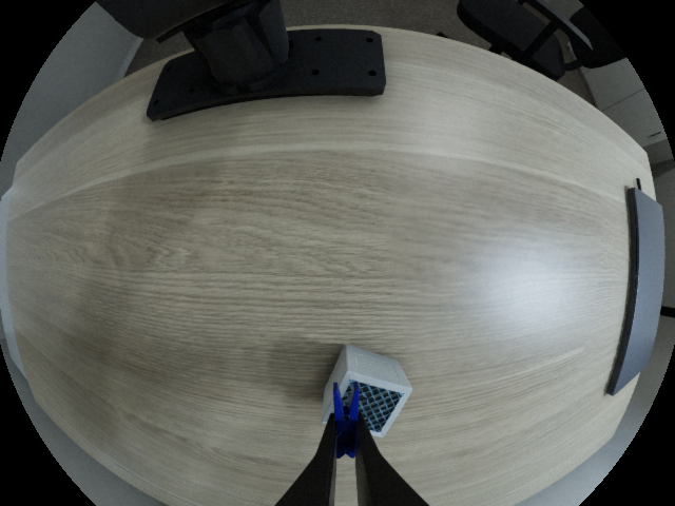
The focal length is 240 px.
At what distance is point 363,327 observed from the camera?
0.15 metres

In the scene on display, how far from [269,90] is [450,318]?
0.20 meters

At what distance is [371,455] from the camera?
0.07 meters

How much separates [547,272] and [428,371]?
0.13 m

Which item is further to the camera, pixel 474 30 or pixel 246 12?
pixel 474 30

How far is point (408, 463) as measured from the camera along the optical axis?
0.491ft

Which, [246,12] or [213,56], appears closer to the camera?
[246,12]

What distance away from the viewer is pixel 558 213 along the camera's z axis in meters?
0.15

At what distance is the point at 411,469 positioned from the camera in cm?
15.0

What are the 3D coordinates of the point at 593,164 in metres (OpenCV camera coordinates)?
(0.291, -0.100, 0.148)

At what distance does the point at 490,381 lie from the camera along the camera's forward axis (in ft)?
0.49

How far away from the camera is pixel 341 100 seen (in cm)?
15.0

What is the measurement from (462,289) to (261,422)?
182 mm

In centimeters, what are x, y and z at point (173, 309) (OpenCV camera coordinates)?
(-12.5, 4.3, 15.1)

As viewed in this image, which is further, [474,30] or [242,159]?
[474,30]

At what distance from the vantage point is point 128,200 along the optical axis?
15.1 centimetres

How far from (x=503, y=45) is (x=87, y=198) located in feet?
3.39
